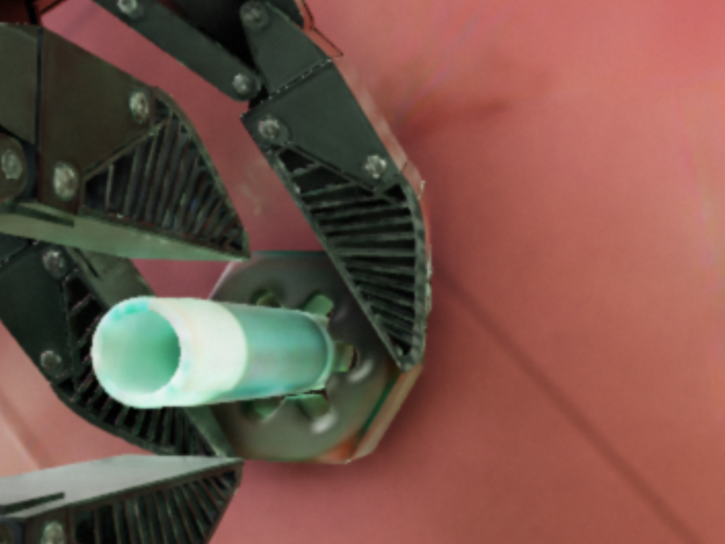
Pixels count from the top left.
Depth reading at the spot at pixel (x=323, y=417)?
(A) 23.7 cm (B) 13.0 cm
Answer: (A) 23.7 cm
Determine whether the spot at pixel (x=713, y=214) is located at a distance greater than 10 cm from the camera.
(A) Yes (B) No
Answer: (A) Yes
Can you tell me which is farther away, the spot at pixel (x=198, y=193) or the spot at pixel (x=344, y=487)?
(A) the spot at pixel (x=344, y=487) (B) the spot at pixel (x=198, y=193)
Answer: (A) the spot at pixel (x=344, y=487)
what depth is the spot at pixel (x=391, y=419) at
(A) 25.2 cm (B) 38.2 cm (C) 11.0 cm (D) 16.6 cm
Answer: (A) 25.2 cm
